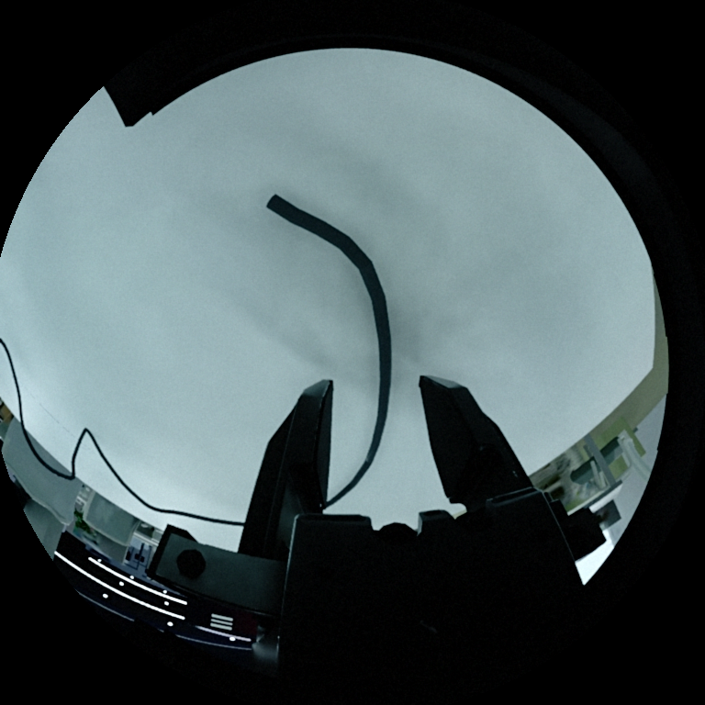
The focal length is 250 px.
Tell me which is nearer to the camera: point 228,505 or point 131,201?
point 131,201

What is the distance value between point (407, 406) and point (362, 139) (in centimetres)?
12.3

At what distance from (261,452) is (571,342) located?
8.33 inches

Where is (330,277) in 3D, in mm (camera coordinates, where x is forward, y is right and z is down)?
(90, -8, -28)

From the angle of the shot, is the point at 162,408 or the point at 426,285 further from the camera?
the point at 162,408

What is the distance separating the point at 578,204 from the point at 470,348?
89 millimetres

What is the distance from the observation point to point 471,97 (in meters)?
0.048

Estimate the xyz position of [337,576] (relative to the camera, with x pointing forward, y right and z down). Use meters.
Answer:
(0.019, -0.002, 0.023)

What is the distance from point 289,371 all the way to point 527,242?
0.396ft

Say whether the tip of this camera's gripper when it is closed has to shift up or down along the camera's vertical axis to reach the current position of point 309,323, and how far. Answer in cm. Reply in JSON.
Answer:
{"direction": "up", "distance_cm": 2.5}

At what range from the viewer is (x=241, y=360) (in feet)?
0.369

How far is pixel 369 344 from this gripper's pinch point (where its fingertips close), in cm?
1.7

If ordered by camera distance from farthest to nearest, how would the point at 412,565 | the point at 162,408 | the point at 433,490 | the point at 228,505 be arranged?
the point at 228,505 > the point at 433,490 > the point at 162,408 > the point at 412,565

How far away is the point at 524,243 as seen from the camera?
7.9 cm

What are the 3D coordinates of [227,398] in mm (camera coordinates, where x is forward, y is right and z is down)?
(128, -71, 26)

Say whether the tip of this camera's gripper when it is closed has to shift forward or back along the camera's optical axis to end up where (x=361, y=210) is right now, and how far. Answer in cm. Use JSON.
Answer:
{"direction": "back", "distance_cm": 3.1}

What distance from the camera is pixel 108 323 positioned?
9.7 centimetres

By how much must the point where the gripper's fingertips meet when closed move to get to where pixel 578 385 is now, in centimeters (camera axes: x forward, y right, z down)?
(2.0, 15.0, 1.1)

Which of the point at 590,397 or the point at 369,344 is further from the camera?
the point at 590,397

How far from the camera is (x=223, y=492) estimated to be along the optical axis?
0.703 feet

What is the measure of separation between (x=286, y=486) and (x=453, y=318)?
0.292ft

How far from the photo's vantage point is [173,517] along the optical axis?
0.350m

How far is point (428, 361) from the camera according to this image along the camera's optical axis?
11.3 centimetres

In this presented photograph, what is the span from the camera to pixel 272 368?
0.378 feet

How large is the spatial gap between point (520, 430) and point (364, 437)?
0.382 feet

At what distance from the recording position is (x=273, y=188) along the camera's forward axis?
0.231 feet

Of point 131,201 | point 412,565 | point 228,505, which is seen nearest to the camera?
point 412,565
